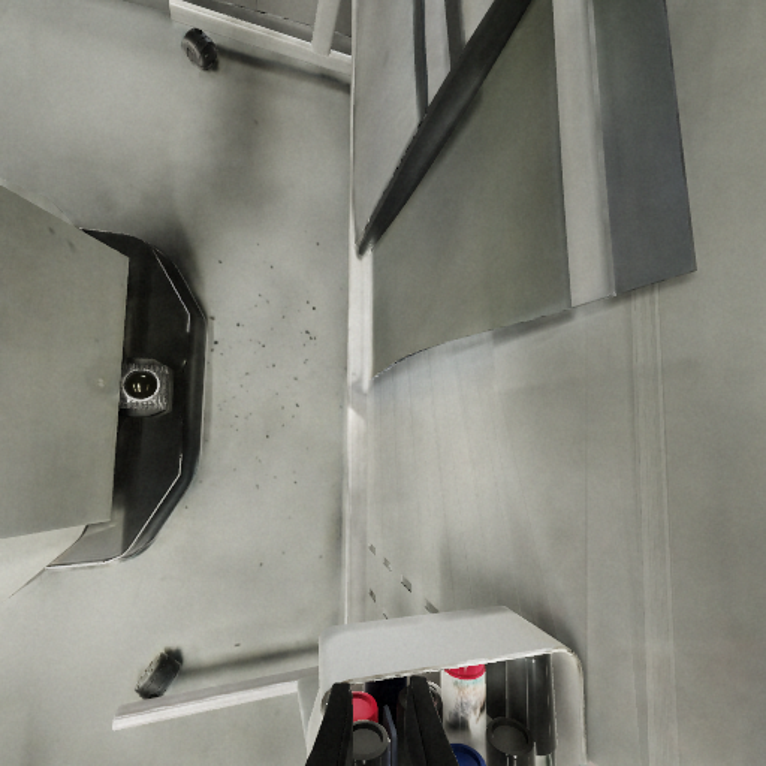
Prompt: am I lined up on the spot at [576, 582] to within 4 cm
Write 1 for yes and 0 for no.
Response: 0

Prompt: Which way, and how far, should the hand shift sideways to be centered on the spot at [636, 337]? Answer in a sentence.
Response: The off-center distance of the spot at [636, 337] from the gripper centerline is 7.5 cm right.

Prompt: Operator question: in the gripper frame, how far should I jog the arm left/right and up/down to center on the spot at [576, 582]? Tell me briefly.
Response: Shift 6.7 cm right and 1.5 cm up.

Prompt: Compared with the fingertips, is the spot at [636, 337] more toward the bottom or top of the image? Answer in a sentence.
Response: The spot at [636, 337] is closer to the top edge than the fingertips.

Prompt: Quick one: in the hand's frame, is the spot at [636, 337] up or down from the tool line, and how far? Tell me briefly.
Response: Move 9.9 cm up.

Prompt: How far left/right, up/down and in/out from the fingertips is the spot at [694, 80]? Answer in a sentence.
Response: Relative to the jaws and in their own frame, the spot at [694, 80] is 8.2 cm right, 16.6 cm up and 2.5 cm forward.

